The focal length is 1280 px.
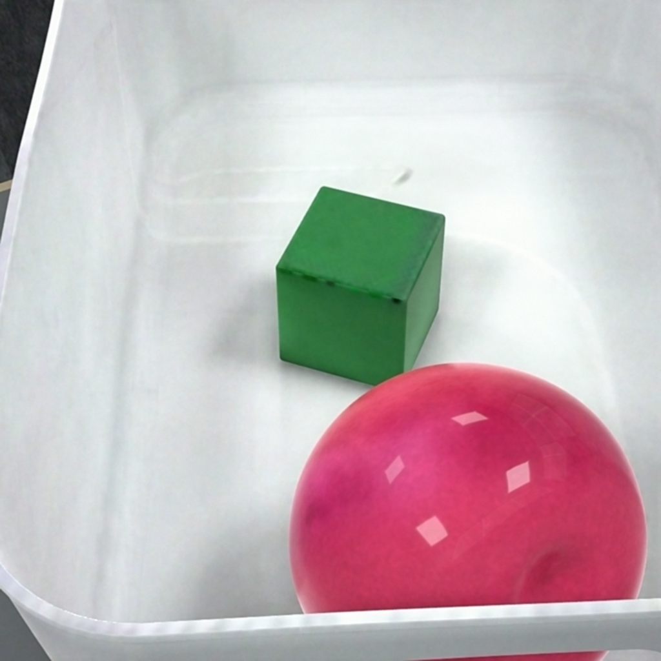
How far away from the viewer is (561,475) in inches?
10.56

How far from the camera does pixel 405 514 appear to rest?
0.869ft

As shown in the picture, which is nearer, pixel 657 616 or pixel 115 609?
pixel 657 616

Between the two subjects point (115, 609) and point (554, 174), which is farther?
point (554, 174)

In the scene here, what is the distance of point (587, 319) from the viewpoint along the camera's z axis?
40.3 cm

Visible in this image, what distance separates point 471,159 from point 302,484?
0.646ft

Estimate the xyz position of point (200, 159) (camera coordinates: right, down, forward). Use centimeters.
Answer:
(-4.6, -6.1, 45.6)

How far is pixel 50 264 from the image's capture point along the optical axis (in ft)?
1.063

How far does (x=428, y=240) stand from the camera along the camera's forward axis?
0.369 m

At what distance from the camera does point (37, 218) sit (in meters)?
0.318

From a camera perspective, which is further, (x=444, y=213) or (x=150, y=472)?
(x=444, y=213)

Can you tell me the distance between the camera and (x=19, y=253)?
301mm

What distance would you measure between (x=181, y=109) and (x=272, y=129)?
1.32 inches

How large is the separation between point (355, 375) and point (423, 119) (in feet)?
0.419

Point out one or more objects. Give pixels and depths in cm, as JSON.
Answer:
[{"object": "green cube", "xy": [350, 311], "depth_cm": 36.5}]

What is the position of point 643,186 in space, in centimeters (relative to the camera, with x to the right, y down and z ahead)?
(10.8, -5.0, 44.4)

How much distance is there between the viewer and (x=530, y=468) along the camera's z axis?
0.873 ft

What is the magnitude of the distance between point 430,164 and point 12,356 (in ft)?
0.682
